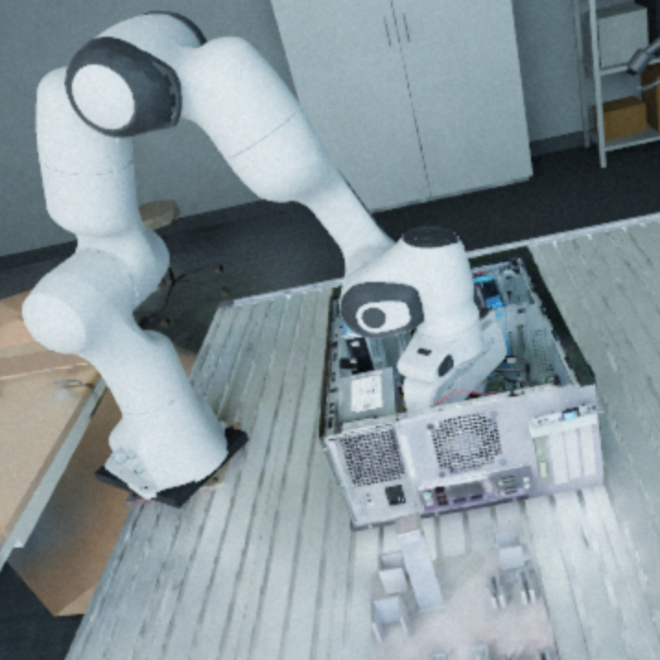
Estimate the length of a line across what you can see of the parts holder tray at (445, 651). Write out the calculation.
Actual size ≈ 20.2 cm
Edges: (370, 629), (541, 599)
Size in the image = √((541 - 370)² + (629 - 599)²) = 174 px
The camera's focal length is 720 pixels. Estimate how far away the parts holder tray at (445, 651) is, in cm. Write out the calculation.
Depth = focal length × actual size / size in the image = 720 × 20.2 / 174 = 83.6 cm
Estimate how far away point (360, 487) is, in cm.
99.5
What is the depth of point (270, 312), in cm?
169.9
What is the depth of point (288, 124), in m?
0.82
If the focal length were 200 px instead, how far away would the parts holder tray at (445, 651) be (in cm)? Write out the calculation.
Depth = focal length × actual size / size in the image = 200 × 20.2 / 174 = 23.2 cm
